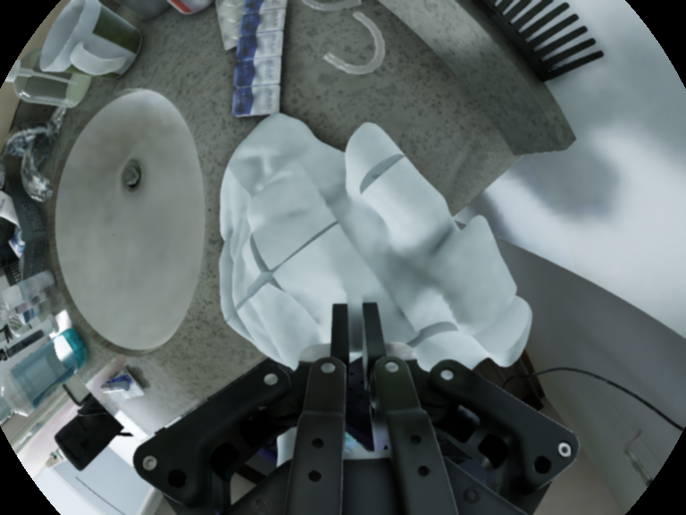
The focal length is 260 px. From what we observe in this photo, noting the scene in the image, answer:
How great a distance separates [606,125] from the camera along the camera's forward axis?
9.3cm

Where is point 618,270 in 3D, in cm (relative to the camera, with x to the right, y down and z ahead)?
(26.7, 1.3, 15.4)

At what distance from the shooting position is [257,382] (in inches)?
2.92

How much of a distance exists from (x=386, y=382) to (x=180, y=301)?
0.41 m

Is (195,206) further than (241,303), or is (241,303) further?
(195,206)

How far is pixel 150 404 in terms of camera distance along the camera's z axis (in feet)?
1.09

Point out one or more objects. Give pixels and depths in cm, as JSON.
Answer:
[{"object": "black comb", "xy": [505, 23], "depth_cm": 10.3}, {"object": "small bottle", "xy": [46, 282], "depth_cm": 25.8}, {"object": "clear retainer", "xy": [322, 6], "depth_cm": 17.1}, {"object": "blue mouthwash bottle", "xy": [66, 358], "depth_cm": 26.1}]

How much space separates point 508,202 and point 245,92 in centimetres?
35.8

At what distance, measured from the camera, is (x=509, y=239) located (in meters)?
0.40

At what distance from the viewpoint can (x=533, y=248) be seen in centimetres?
33.0

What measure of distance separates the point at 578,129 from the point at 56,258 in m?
0.73

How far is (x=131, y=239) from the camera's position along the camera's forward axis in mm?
400

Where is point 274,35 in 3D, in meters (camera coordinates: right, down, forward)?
(-0.063, -0.206, 0.177)

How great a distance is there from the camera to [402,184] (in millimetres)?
105

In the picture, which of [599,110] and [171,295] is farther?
[171,295]

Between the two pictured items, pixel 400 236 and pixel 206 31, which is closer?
pixel 400 236

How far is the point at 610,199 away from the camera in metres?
0.13

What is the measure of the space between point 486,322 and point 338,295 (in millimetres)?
75
